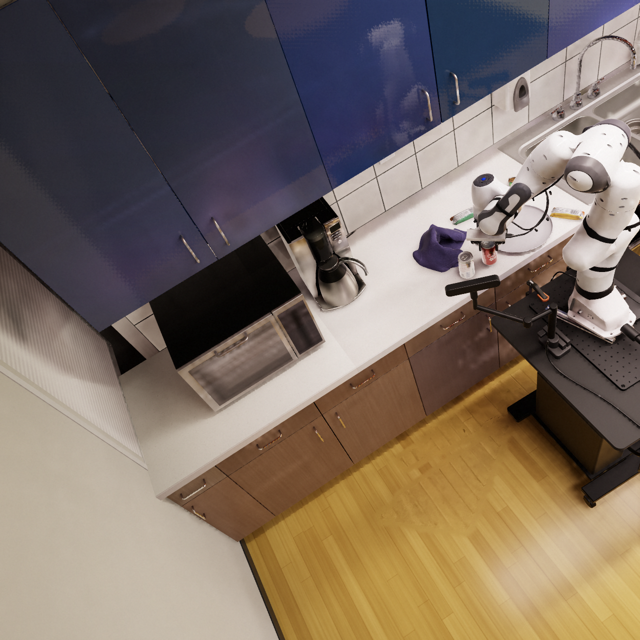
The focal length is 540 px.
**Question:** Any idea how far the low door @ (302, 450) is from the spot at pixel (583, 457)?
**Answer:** 1.17 meters.

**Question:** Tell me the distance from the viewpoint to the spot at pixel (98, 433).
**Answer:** 1.79 meters.

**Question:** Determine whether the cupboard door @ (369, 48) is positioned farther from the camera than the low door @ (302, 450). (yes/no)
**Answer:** No.

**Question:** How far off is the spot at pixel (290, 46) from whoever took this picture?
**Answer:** 1.39 meters.

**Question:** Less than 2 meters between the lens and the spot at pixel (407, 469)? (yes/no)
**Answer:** No.

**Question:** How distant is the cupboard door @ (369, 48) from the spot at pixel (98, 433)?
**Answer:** 1.47 meters.

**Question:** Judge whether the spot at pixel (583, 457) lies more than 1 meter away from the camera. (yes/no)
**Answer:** Yes.

